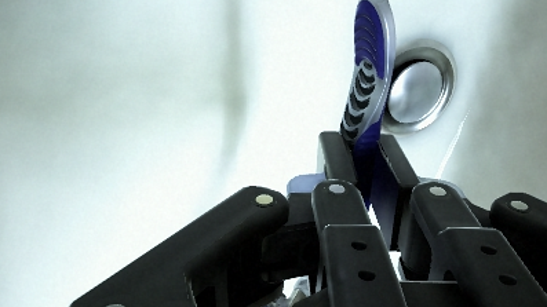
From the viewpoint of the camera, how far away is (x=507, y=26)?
292 millimetres

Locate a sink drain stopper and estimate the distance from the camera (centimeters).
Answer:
[405,91], 28.8 centimeters

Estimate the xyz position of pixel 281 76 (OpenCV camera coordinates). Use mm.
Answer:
(4, -35, 240)

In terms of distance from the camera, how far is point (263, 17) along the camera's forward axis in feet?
0.74

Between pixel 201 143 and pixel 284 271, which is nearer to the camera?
pixel 284 271

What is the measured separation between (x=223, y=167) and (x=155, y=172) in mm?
34

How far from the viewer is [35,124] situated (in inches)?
7.22

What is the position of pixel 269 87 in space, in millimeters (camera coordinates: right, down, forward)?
(-2, -30, 238)

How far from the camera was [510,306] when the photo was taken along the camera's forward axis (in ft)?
0.29

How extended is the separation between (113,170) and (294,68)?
0.09 m

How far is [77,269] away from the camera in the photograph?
0.717 ft

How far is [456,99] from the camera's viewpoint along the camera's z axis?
1.023 ft

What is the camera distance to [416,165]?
0.32 m

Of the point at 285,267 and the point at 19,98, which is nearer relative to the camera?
the point at 285,267

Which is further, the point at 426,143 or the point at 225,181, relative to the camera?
the point at 426,143

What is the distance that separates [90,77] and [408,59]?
6.77 inches

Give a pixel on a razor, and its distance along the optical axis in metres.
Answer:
(372, 10), 0.144 metres

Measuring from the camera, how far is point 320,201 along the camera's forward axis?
123 millimetres

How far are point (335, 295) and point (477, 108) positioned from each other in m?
0.26
